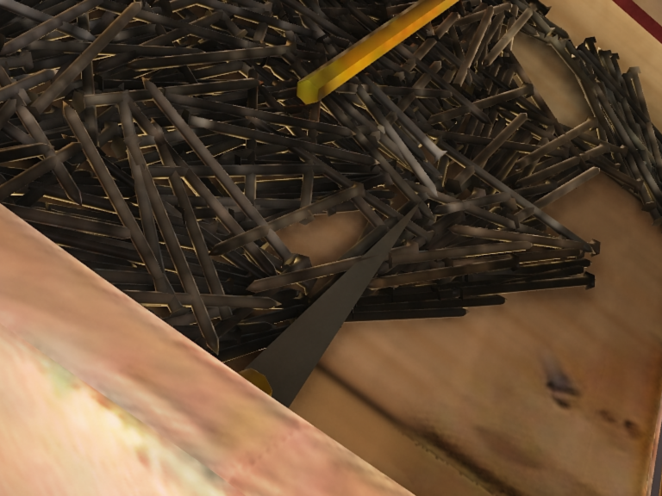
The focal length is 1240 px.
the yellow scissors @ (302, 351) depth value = 23.7 cm
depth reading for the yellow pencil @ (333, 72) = 28.5 cm
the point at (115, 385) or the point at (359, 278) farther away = the point at (359, 278)
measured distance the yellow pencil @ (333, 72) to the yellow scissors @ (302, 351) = 7.7 cm
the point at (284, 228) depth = 26.4 cm
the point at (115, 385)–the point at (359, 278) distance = 14.1 cm
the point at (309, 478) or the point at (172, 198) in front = the point at (309, 478)
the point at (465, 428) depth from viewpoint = 25.7 cm
